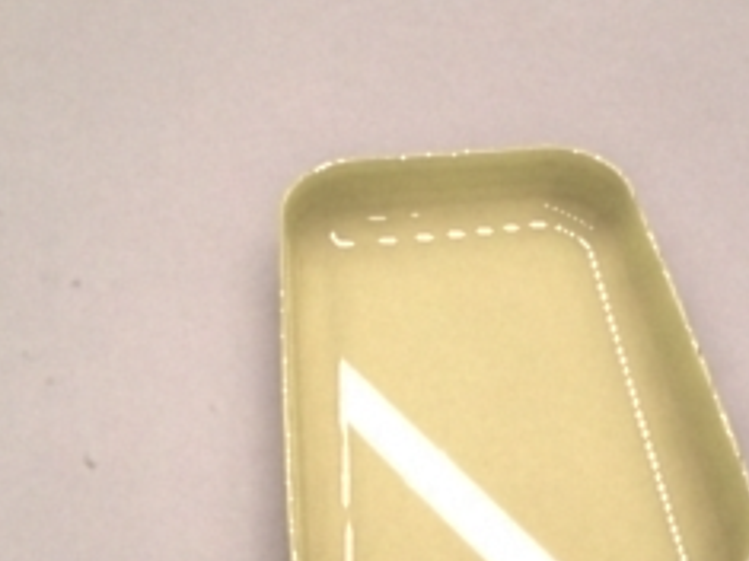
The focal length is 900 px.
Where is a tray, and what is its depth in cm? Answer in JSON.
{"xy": [575, 502], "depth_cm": 18.2}
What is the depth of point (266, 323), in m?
0.213
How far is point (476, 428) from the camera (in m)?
0.193
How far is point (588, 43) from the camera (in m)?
0.290
